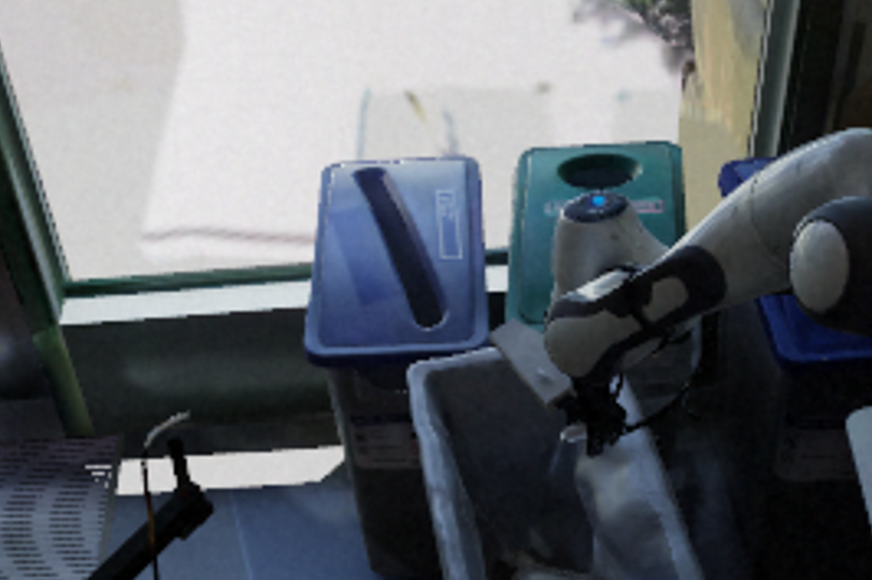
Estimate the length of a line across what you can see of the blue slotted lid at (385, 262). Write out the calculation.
Real span ~ 28.4 cm
Edges: (311, 266), (485, 257)
Apparent span = sqrt((485 - 311)**2 + (266 - 257)**2) = 174 px
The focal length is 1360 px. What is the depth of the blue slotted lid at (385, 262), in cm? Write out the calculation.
Depth = focal length * real span / apparent span = 1360 * 28.4 / 174 = 222.0 cm
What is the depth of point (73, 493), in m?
2.784
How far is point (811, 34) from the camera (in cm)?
225.8
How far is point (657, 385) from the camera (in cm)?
206.9
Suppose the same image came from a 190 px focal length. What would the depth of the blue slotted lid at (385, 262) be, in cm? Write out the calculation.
Depth = focal length * real span / apparent span = 190 * 28.4 / 174 = 31.0 cm
